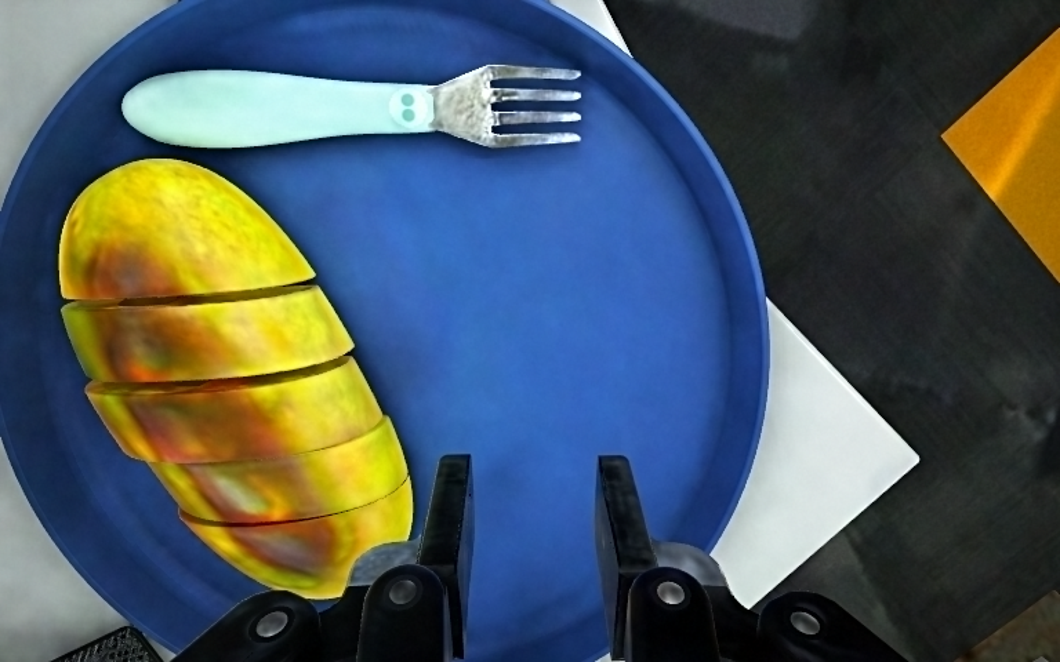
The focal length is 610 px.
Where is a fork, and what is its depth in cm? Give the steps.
Position in the image: (199, 95)
Endpoints: (121, 106), (491, 106)
Apparent span = 491 - 121 = 370 px
Real span ≈ 10.7 cm
Depth = focal length * real span / apparent span = 610 * 10.7 / 370 = 17.6 cm
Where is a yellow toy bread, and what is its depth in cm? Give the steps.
Position in the image: (258, 399)
Endpoints: (124, 450), (333, 311)
Apparent span = sqrt((333 - 124)^2 + (450 - 311)^2) = 251 px
Real span ≈ 7.2 cm
Depth = focal length * real span / apparent span = 610 * 7.2 / 251 = 17.5 cm
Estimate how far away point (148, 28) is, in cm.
17.1
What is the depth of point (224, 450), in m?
0.18
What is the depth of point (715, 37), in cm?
116.5
